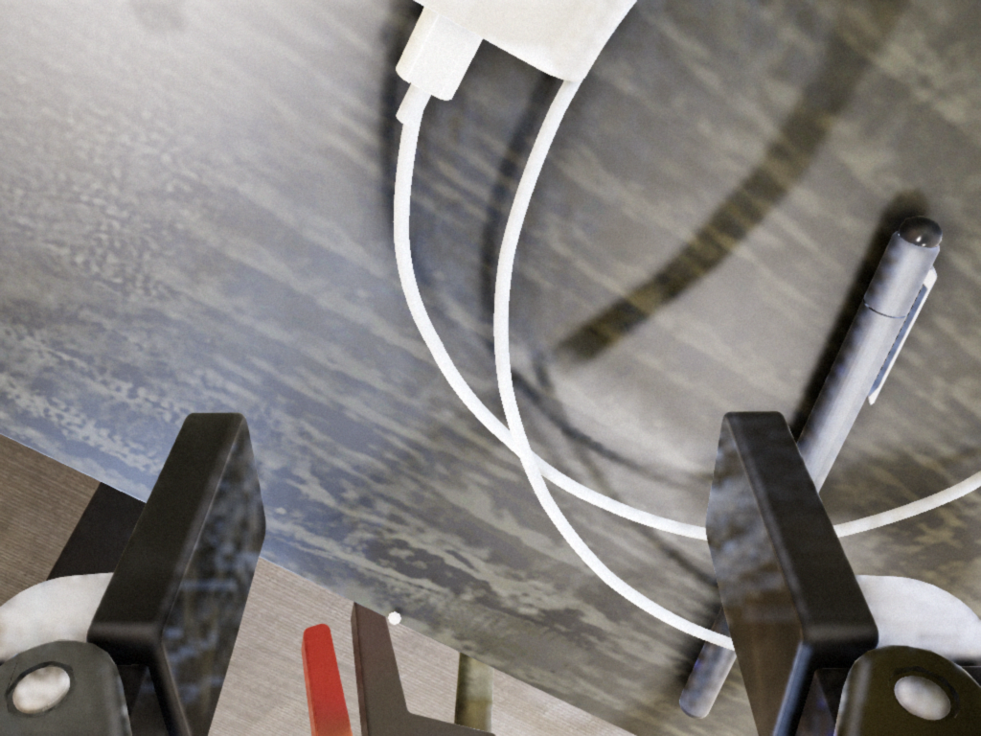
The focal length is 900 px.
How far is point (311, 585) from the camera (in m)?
1.327
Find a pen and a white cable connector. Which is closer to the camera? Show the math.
Pen: pixel (895, 269), depth ≈ 17.1 cm
White cable connector: pixel (444, 67), depth ≈ 14.3 cm
Comparison: 14.3 < 17.1
Answer: white cable connector
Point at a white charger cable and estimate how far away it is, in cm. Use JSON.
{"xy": [551, 473], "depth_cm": 19.6}
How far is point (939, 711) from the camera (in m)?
0.075
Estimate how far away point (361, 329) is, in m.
0.192
